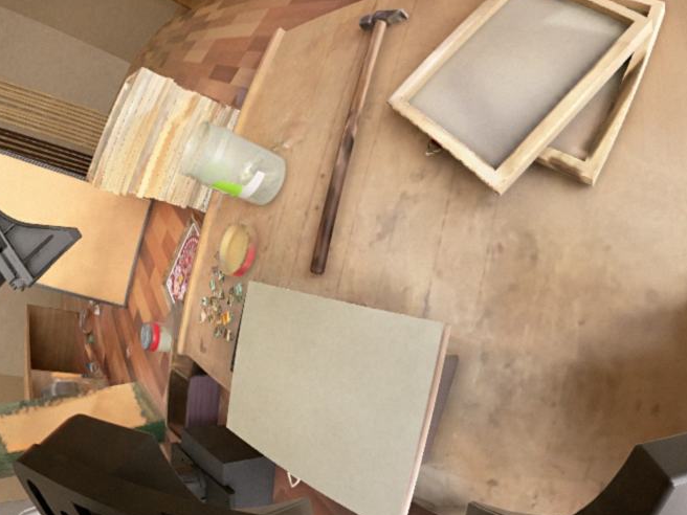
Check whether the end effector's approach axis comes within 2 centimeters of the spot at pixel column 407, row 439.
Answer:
no
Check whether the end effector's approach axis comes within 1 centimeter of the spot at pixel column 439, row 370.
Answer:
no
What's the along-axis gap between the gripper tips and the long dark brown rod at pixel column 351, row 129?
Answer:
31.0 centimeters
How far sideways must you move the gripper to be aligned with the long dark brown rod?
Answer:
left 4.7 centimeters
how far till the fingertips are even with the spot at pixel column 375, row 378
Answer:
12.7 centimeters
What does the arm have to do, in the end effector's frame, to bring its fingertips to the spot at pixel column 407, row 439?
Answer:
right 1.1 centimeters, then down 3.9 centimeters, then forward 9.6 centimeters
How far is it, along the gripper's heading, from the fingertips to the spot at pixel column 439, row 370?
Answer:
11.5 centimeters
